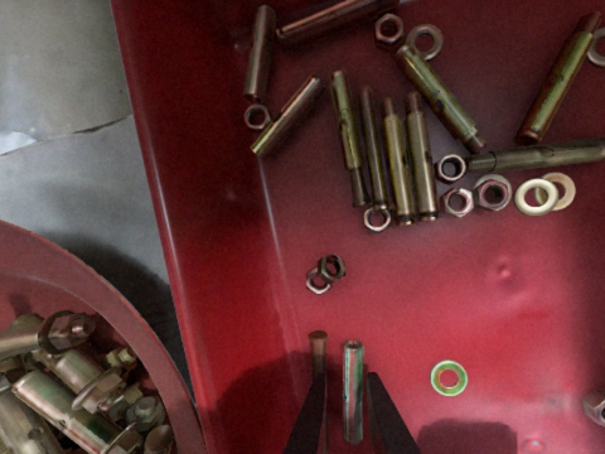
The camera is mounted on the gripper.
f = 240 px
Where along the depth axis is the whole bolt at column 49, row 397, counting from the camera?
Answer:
10.5 centimetres
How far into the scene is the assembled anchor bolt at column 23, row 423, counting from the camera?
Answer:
10.4 centimetres
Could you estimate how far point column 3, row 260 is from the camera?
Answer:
11.2 centimetres
